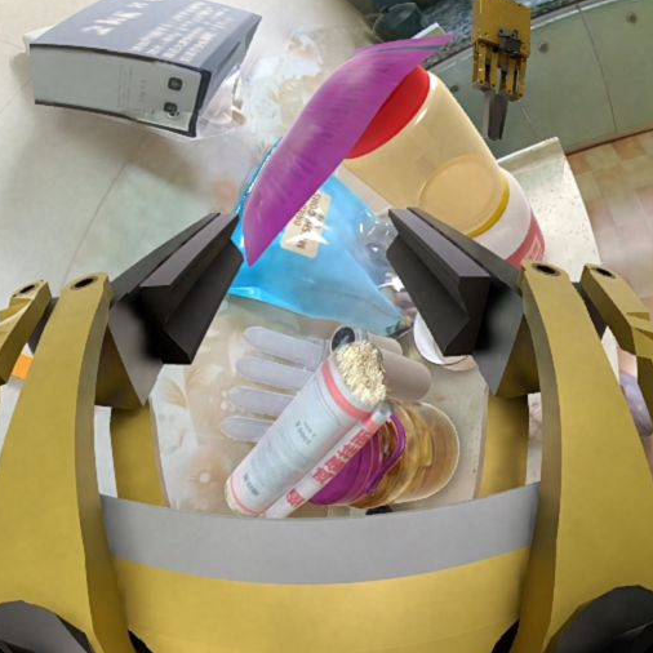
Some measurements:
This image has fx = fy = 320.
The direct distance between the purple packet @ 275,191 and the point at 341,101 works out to 85 mm.
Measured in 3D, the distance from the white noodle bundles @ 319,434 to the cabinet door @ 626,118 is 1636 mm.
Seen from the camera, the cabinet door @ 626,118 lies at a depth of 710 mm.
